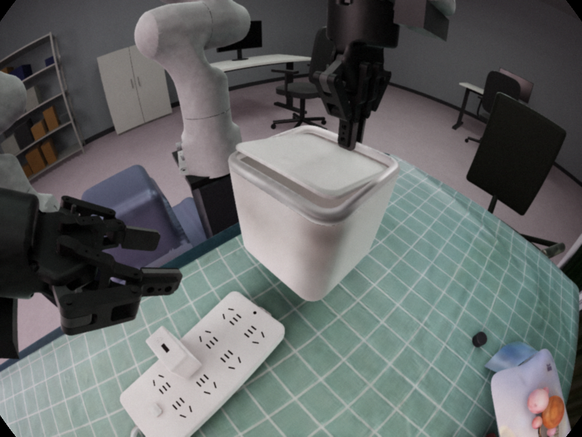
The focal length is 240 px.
What distance separates the white plug adapter at (183, 366) from point (186, 130)? A rough figure will do. Tell me briefly.
Answer:
Roughly 46cm.
nearer the camera? point (145, 218) or the white plug adapter at (183, 366)
Tell me briefly.
Answer:
the white plug adapter at (183, 366)
What is the distance between the white bin at (327, 257) and point (379, 50), measured point to point? A rough figure will do. Tell me briefly.
Answer:
Roughly 23cm in a straight line.
What's the camera's distance to the white power strip at (181, 401)? A rough figure will do. Answer in a sentence.
Answer:
That's 19cm.
Please identify which of the white bin at (327, 257) and point (420, 330) is nearest the camera. Tell me briefly.
Answer:
The white bin at (327, 257), I think.
Now find how far the white power strip at (181, 401) is from point (420, 330). A rough figure will do. Tell me briefly.
Answer:
About 32cm, straight-line.
